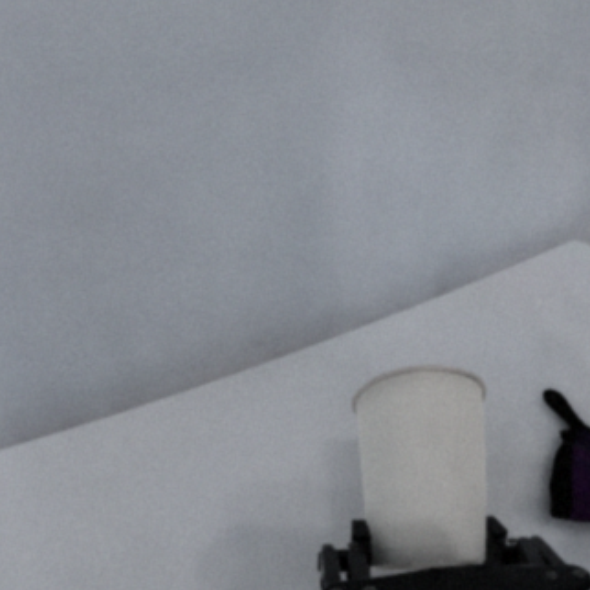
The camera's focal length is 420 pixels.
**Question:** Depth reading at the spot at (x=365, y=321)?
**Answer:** The spot at (x=365, y=321) sits about 42.5 centimetres away.

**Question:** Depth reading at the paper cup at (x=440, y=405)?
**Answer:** The paper cup at (x=440, y=405) sits about 16.5 centimetres away.

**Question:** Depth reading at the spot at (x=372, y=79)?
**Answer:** The spot at (x=372, y=79) sits about 28.0 centimetres away.

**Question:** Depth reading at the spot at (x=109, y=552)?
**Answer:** The spot at (x=109, y=552) sits about 21.3 centimetres away.

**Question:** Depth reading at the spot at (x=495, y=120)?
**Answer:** The spot at (x=495, y=120) sits about 36.4 centimetres away.

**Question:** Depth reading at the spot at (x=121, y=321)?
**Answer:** The spot at (x=121, y=321) sits about 28.8 centimetres away.

